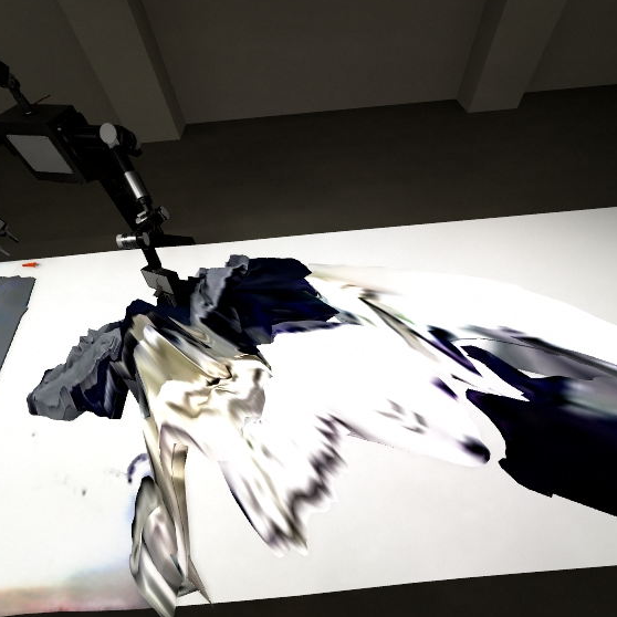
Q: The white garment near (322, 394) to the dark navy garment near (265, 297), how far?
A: I'd say 0.450 m.
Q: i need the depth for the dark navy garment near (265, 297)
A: It's roughly 1.225 m from the lens.
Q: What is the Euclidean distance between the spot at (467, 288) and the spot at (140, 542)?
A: Just about 1.291 m.
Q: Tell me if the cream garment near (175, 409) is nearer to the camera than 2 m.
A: yes
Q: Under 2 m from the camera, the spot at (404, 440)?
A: yes
